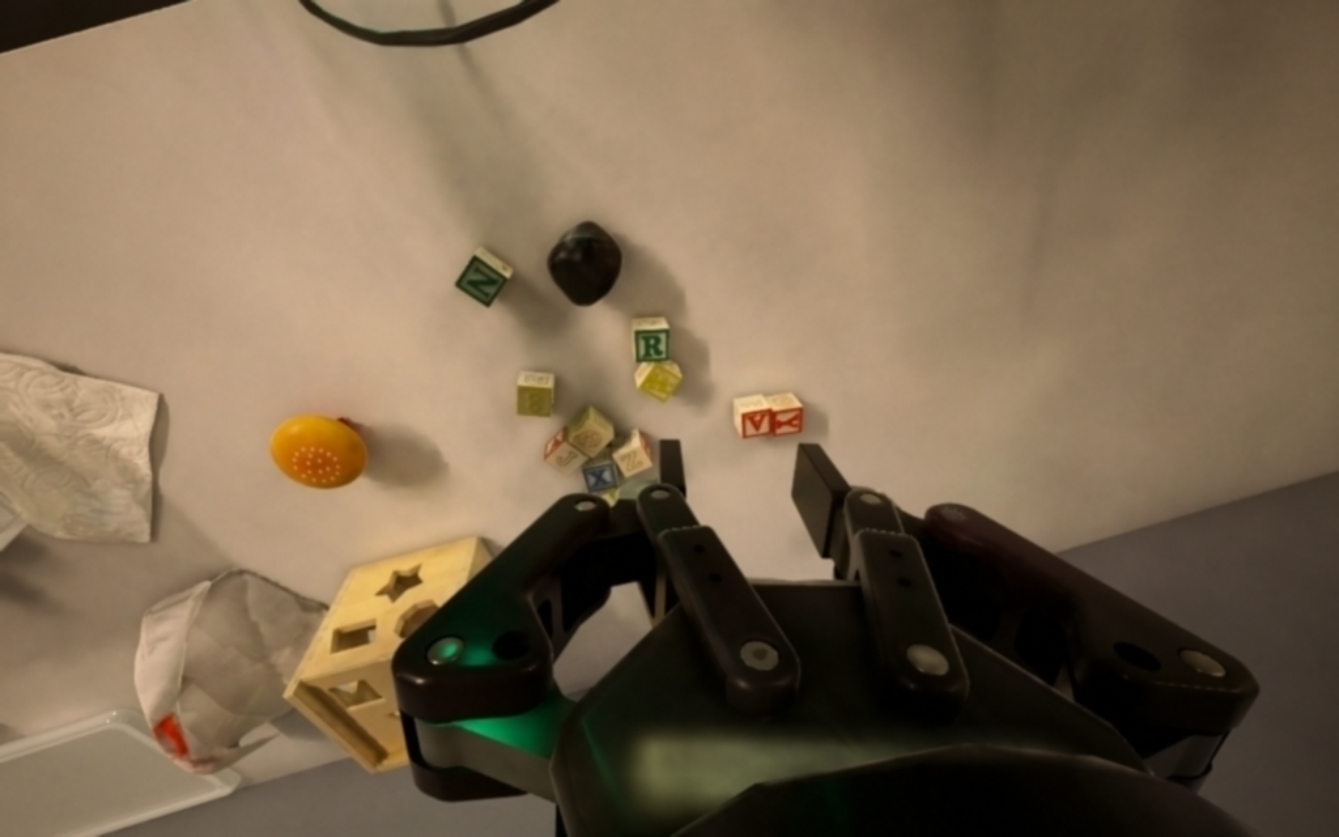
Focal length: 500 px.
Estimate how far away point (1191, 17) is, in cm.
38.8
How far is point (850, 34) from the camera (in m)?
0.36
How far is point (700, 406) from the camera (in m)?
0.50
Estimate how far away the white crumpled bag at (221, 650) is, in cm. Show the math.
True size ≈ 22.4 cm
Endpoints: (180, 767), (250, 572)
Size in pixels = √((250 - 180)² + (767 - 572)²) = 207 px
Distance = focal length × true size / size in pixels = 500 × 22.4 / 207 = 54.1 cm
